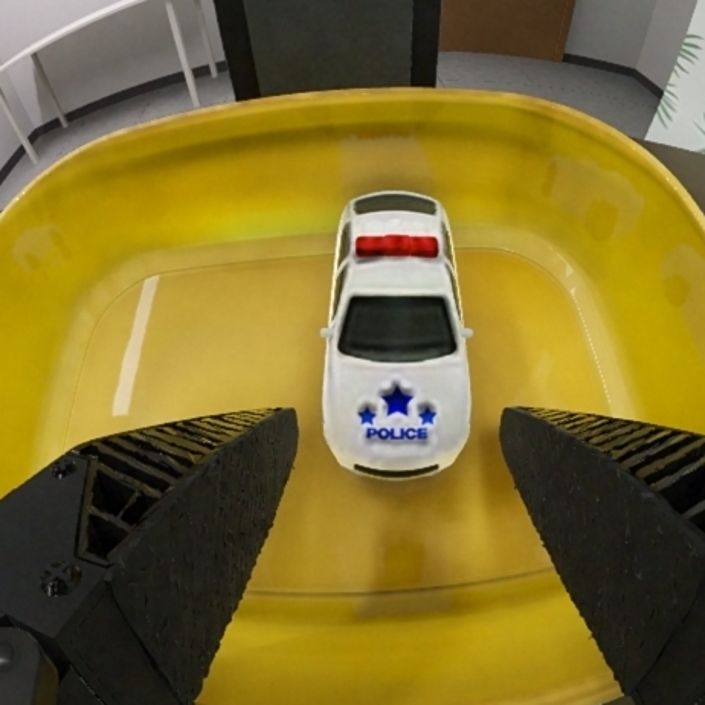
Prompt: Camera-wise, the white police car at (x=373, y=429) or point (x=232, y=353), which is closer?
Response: the white police car at (x=373, y=429)

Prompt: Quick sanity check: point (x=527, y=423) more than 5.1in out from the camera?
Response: nope

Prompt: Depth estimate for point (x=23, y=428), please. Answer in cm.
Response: approx. 11.4cm

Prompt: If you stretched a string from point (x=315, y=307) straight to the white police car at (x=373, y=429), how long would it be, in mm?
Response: approx. 63mm

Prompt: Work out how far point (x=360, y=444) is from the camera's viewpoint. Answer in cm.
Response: approx. 10.1cm

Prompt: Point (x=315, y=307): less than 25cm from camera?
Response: yep

